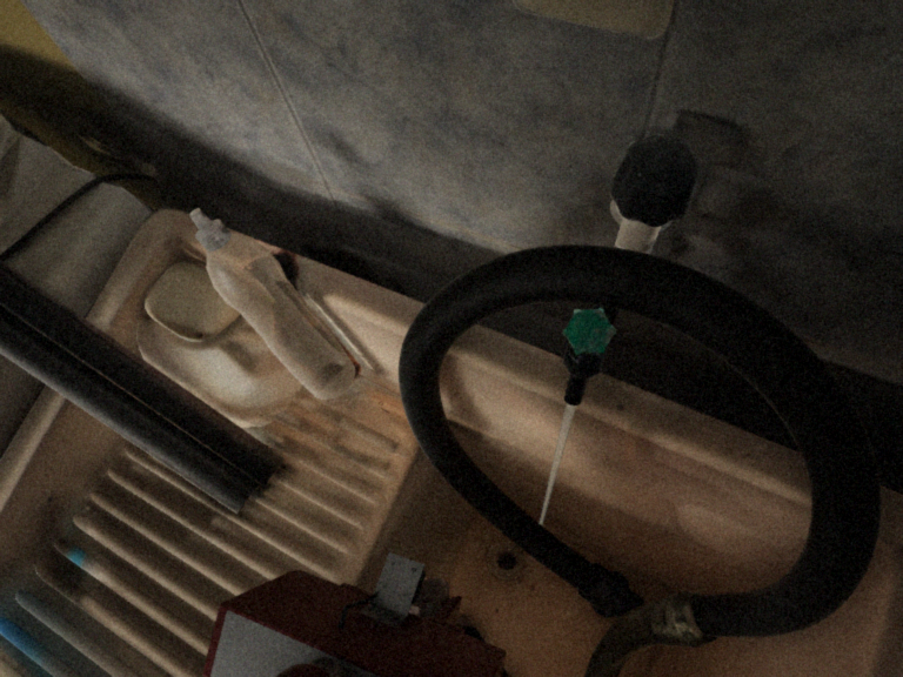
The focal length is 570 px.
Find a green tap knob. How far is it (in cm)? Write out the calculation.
Pixel: (582, 327)
Opposite edges: (562, 332), (616, 330)
Span in pixels = √((616 - 562)² + (332 - 330)²) = 54 px
Physical span ≈ 2.9 cm
Distance = focal length × physical span / span in pixels = 570 × 2.9 / 54 = 30.6 cm
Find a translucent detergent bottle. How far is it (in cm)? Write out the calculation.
Pixel: (318, 362)
Opposite edges: (259, 334), (303, 300)
Span in pixels = √((303 - 259)² + (334 - 300)²) = 56 px
Physical span ≈ 5.1 cm
Distance = focal length × physical span / span in pixels = 570 × 5.1 / 56 = 51.9 cm
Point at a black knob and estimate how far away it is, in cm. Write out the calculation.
Pixel: (661, 160)
Opposite edges: (618, 167), (695, 192)
Span in pixels = √((695 - 618)² + (192 - 167)²) = 81 px
Physical span ≈ 4.7 cm
Distance = focal length × physical span / span in pixels = 570 × 4.7 / 81 = 33.1 cm
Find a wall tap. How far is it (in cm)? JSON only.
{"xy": [580, 376], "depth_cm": 35.5}
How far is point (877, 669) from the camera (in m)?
0.378
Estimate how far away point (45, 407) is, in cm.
56.7
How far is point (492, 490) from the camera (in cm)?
63.3
